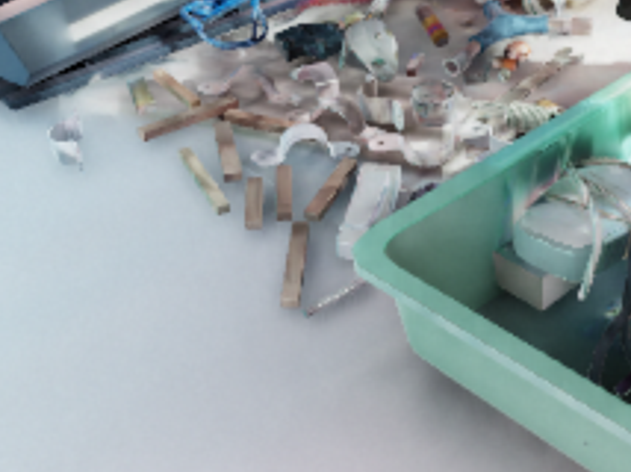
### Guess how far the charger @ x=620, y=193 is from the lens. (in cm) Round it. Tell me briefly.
50cm or so.

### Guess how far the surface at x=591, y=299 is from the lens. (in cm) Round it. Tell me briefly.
51cm or so.

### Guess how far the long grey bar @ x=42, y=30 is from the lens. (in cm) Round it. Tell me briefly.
72cm or so.

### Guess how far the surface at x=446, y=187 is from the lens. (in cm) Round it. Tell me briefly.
50cm or so.

